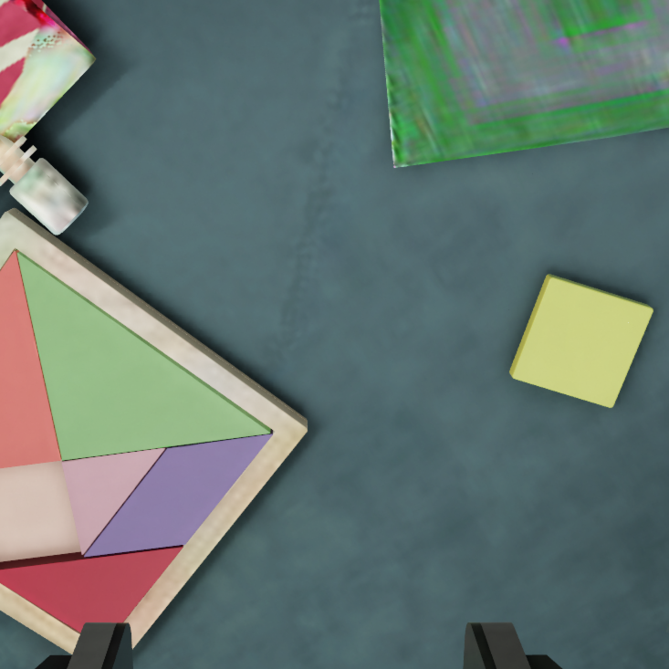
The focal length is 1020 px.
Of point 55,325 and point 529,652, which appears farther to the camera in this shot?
point 529,652

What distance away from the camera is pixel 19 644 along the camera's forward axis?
0.361 metres

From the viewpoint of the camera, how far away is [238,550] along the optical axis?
1.162 ft

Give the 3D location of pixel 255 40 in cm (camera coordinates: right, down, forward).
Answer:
(-2.4, -8.9, 31.0)

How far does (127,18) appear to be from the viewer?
30.7 cm

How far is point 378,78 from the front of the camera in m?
0.315

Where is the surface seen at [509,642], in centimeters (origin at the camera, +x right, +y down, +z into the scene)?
(2.7, 4.7, 15.6)

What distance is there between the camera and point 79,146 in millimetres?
317

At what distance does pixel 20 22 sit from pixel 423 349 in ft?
0.519

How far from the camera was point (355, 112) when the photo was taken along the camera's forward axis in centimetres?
31.7

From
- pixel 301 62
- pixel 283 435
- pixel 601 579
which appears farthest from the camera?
pixel 601 579

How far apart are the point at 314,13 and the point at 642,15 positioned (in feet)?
0.322

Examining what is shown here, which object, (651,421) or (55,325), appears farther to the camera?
(651,421)

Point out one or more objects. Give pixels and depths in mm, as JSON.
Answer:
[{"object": "wooden tangram board", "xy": [37, 495], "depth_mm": 344}]

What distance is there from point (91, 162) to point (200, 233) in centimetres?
4.0

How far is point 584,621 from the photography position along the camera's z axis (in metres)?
0.365

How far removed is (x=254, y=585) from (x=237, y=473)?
1.88 inches

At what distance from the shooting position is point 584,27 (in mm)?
312
